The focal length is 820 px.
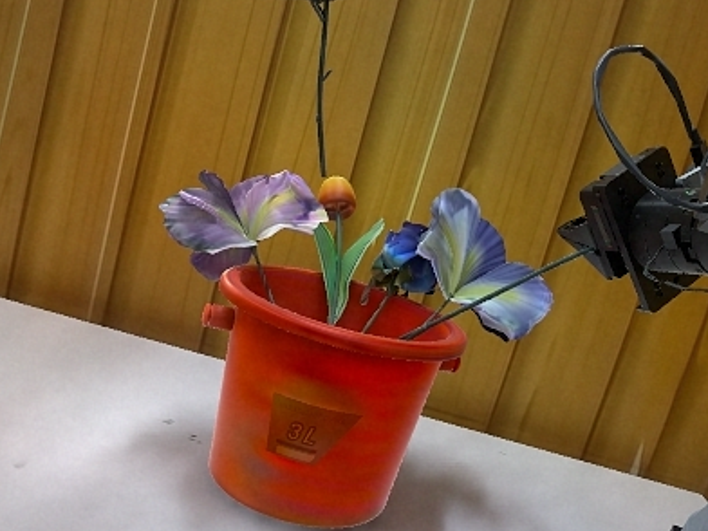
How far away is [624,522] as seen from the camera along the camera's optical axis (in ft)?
2.526

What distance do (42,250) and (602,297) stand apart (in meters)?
0.641

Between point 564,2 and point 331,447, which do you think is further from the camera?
point 564,2

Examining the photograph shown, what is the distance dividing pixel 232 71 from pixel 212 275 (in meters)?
0.291

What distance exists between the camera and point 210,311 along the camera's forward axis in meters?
0.623

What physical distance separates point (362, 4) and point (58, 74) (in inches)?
13.56

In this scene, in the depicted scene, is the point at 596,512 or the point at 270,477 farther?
the point at 596,512

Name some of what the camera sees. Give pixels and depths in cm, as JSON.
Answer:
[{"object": "orange tulip", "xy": [342, 194], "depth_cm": 76.5}, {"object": "blue purple iris", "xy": [459, 228], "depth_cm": 69.1}, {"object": "blue rose", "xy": [401, 260], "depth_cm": 71.1}]

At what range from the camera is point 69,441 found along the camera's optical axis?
649mm

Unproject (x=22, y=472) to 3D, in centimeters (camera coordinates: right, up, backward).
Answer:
(-23.0, -14.4, -58.6)

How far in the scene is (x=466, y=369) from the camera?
0.939 meters

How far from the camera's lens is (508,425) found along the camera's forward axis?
3.097 ft

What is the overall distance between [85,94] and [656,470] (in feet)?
2.555

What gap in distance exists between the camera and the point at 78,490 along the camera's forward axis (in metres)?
0.580

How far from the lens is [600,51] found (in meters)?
0.878

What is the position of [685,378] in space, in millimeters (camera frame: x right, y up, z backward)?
(381, -130, -920)

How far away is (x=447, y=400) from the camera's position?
3.105 feet

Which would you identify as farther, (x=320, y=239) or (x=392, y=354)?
(x=320, y=239)
